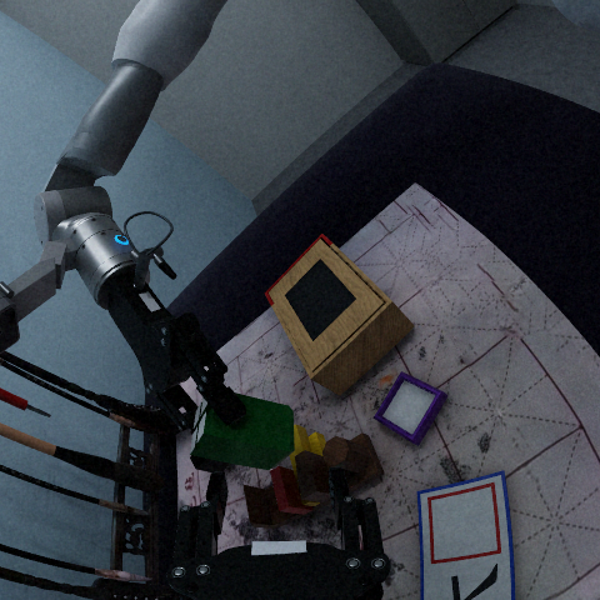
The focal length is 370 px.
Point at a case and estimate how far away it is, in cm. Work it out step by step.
Location: (370, 349)
Edge pixels: (296, 351), (369, 278)
Apparent size = √((369 - 296)² + (351 - 278)²) = 103 px
True size ≈ 10.3 cm
Distance = focal length · true size / apparent size = 370 · 10.3 / 103 = 37.0 cm
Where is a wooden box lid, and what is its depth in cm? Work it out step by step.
Location: (333, 309)
Edge pixels: (291, 332), (353, 271)
Apparent size = √((353 - 291)² + (332 - 271)²) = 87 px
True size ≈ 9.2 cm
Distance = focal length · true size / apparent size = 370 · 9.2 / 87 = 39.1 cm
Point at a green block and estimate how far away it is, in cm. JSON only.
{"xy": [213, 436], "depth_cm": 22.4}
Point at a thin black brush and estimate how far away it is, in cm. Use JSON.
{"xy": [108, 505], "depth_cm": 35.0}
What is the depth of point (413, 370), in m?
0.320
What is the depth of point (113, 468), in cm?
37.3
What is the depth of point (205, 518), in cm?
15.3
